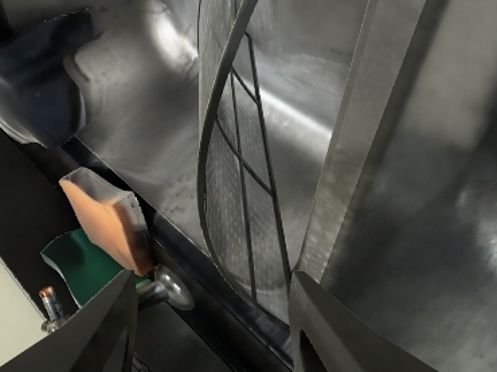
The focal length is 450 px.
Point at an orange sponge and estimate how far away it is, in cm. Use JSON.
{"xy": [129, 239], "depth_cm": 36.4}
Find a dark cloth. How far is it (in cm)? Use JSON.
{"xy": [22, 101], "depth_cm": 44.4}
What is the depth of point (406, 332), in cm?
30.7
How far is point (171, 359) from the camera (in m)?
0.419
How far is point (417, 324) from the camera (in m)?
0.310
